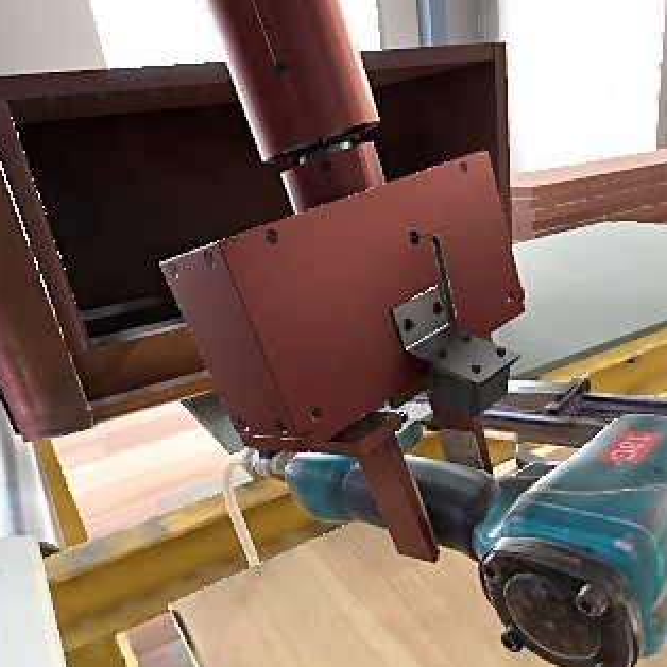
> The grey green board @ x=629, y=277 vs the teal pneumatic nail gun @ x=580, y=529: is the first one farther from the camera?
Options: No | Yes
Yes
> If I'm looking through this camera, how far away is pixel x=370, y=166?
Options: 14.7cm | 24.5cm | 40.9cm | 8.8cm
24.5cm
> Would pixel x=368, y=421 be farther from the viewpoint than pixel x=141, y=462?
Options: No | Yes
No
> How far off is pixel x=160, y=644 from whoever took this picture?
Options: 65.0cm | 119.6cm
119.6cm
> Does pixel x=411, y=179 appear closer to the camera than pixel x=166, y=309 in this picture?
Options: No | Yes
Yes
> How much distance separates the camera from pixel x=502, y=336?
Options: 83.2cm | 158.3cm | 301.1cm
83.2cm
